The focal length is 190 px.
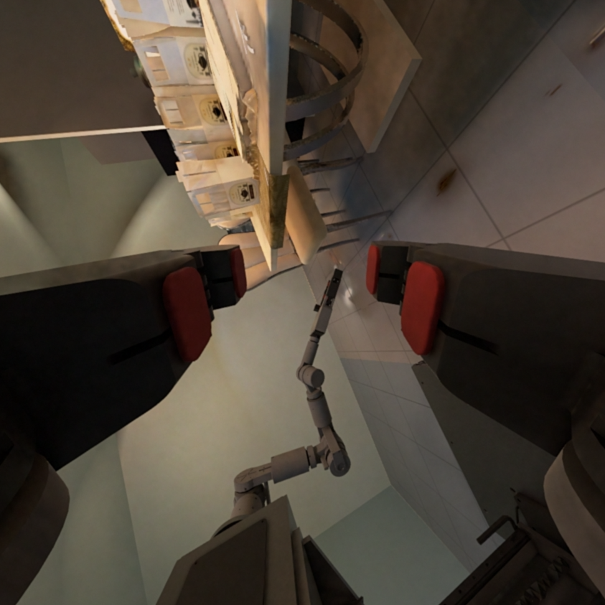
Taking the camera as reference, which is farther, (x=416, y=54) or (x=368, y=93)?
(x=368, y=93)

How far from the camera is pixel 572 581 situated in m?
0.35

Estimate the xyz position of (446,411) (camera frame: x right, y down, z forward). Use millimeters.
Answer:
(459, 342, 595)

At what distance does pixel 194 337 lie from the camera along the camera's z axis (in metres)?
0.08

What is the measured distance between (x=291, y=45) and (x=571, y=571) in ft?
6.73

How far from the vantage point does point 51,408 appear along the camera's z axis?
45 millimetres

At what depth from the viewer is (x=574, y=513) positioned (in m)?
0.03

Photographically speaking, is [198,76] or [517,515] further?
[198,76]

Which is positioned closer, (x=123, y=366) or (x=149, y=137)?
(x=123, y=366)

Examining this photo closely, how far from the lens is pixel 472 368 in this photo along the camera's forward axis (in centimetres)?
5.4

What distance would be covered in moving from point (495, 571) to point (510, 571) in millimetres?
34

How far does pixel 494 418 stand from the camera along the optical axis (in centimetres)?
5.2

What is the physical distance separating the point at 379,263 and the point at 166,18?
835 millimetres

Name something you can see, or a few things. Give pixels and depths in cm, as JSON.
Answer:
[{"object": "gold leaf-patterned table runner", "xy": [276, 198], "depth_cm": 54.6}]

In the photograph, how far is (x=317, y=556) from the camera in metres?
0.36

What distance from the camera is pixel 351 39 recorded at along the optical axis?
0.86 m

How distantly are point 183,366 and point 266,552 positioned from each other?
0.50 metres

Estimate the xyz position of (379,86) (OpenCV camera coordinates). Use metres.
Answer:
(0.345, -0.949, 0.833)
